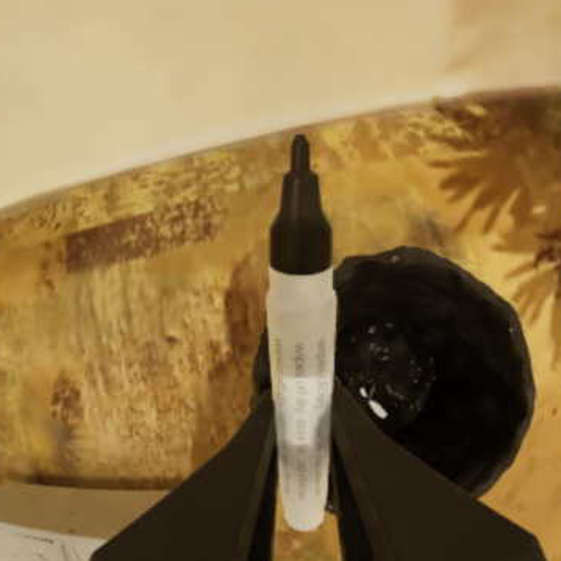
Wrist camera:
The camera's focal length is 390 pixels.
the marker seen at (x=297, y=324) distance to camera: 82 mm
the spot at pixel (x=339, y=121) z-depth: 651 mm
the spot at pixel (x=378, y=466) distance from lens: 62 mm
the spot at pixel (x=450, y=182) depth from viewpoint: 610 mm
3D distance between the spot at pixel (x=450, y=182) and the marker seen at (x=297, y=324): 624 mm
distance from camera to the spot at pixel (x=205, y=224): 654 mm
